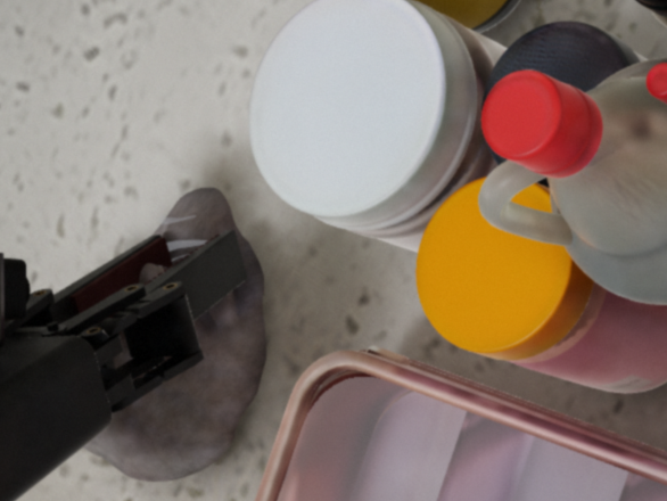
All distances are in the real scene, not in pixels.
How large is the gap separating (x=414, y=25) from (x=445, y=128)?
42mm

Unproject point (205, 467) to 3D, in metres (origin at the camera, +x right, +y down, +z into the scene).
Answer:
(-0.055, 0.093, 1.228)

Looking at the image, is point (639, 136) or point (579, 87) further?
point (579, 87)

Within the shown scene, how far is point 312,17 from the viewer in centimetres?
111.3

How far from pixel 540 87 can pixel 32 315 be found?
1.084ft

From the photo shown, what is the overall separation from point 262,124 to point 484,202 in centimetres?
17.7

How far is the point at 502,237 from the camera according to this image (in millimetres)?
1046

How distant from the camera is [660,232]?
96.8 cm

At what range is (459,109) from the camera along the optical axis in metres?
1.080

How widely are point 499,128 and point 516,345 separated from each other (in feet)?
0.438

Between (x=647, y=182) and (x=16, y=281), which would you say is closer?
(x=647, y=182)

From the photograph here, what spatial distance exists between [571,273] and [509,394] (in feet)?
0.361

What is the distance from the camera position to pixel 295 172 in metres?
1.103

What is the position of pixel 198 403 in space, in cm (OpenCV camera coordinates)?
(-5.8, 6.5, 122.4)

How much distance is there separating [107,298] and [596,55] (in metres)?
0.230

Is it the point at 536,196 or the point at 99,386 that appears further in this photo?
the point at 99,386

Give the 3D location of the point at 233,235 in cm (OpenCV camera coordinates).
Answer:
(-4.3, -0.7, 123.0)

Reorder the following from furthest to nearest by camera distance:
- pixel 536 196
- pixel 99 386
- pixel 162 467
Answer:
pixel 162 467
pixel 99 386
pixel 536 196

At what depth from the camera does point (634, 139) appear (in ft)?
3.115

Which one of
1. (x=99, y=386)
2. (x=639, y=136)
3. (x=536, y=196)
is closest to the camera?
(x=639, y=136)

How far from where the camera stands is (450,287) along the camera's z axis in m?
1.054

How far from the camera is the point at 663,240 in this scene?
3.188 ft

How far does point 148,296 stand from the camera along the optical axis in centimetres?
115.0
